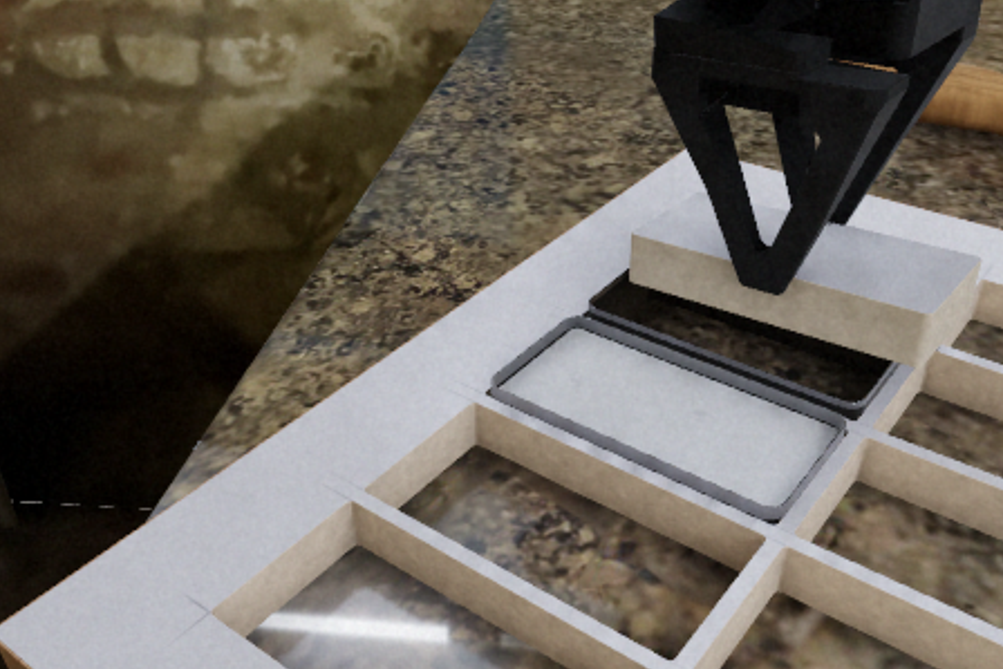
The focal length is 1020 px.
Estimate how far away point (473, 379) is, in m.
0.343
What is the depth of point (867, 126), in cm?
26.0
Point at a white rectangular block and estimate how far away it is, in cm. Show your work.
Position in the image: (910, 294)
Edges: (631, 237), (964, 315)
Size in pixels = √((964 - 631)² + (315 - 237)²) = 342 px
Actual size ≈ 10.7 cm
Depth = focal length × actual size / size in pixels = 1020 × 10.7 / 342 = 31.9 cm
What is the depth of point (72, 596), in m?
0.270
